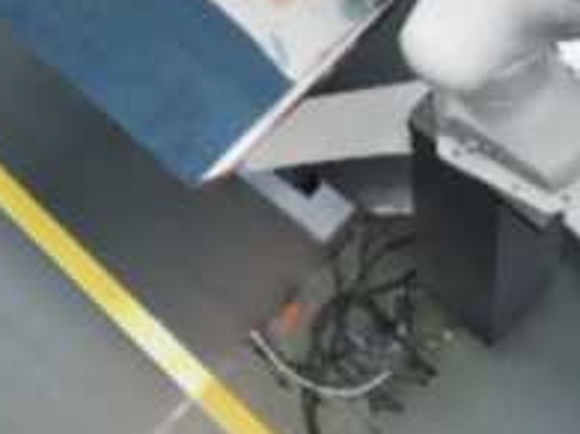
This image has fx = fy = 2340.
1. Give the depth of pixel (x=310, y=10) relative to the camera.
9.2 feet
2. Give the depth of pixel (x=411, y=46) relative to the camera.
7.8 feet
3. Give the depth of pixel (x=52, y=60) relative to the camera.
9.2 feet
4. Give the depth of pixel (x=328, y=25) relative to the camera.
9.2 feet
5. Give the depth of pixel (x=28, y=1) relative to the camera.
9.3 feet
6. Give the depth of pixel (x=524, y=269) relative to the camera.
10.5 feet
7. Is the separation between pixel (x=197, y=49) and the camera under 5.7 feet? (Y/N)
N
